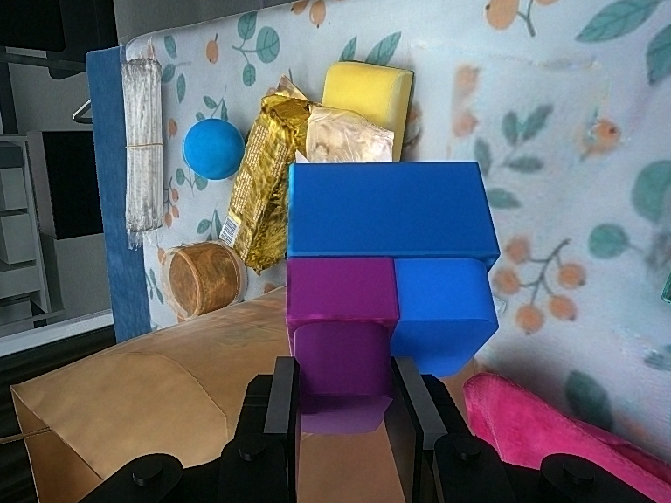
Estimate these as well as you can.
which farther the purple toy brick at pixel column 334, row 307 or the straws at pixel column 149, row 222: straws
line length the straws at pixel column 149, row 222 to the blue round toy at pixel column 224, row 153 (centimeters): 21
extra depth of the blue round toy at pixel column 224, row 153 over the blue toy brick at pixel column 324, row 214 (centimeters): 31
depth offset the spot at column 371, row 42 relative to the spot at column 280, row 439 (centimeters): 27
